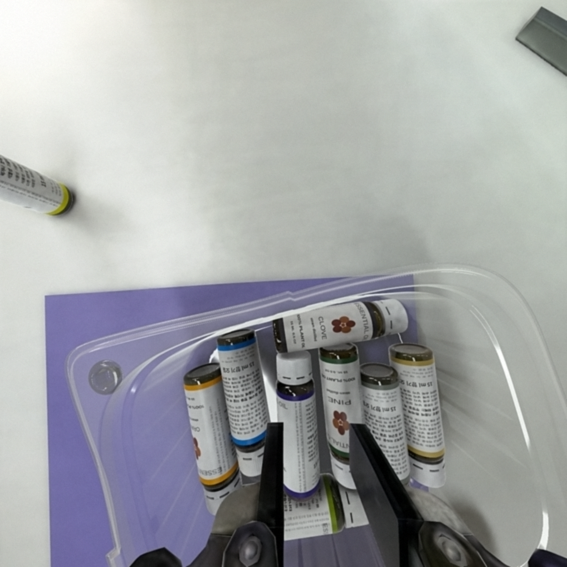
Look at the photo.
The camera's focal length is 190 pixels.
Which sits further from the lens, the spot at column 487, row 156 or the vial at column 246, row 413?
spot at column 487, row 156
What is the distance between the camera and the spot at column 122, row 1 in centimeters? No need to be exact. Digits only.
14
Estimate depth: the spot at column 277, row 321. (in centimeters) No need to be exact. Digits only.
11
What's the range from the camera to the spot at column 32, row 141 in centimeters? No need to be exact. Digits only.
13
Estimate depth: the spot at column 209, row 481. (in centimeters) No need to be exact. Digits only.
10
